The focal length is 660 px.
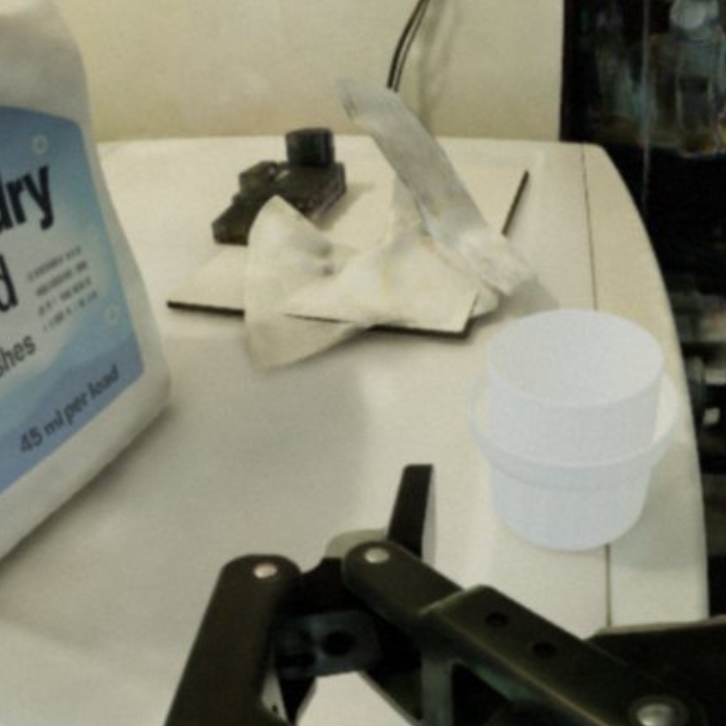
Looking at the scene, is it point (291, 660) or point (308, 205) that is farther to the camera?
point (308, 205)

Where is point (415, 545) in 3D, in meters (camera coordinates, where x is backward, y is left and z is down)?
(-0.118, -0.009, 0.033)

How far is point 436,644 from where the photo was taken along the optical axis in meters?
0.088

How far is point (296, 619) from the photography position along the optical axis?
0.344 ft

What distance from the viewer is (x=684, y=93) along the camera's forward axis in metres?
0.861

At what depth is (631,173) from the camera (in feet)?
3.374

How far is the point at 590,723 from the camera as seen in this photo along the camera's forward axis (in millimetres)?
64

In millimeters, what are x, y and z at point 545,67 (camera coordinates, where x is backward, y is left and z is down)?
(-724, -216, -357)

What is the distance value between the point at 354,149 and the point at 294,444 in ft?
1.553

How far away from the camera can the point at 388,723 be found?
0.174m

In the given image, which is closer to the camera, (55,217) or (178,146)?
(55,217)

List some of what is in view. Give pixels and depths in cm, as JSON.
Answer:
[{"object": "white round container", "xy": [591, 385], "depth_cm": 24.1}, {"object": "crumpled cloth", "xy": [281, 260], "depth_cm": 38.9}]

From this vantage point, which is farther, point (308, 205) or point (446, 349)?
point (308, 205)

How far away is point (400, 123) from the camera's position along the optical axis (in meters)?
0.342

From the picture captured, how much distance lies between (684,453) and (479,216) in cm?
19.9

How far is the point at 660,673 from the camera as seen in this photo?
0.077m

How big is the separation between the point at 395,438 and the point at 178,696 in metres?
0.211

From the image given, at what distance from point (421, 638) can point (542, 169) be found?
559 mm
